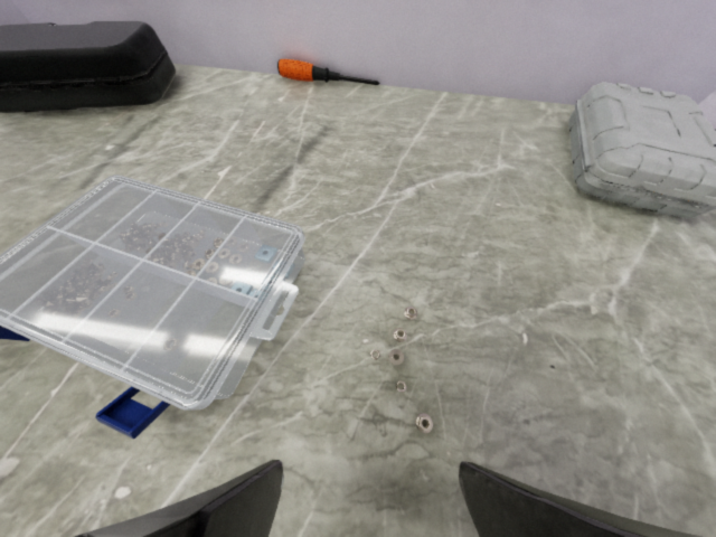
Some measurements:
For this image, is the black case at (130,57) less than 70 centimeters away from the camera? yes
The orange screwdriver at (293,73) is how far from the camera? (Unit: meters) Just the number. 0.396
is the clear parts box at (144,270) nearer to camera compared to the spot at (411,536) no
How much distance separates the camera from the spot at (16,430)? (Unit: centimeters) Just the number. 14.8
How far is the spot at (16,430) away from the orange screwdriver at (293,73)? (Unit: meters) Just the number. 0.531
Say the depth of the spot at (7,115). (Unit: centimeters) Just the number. 34.2
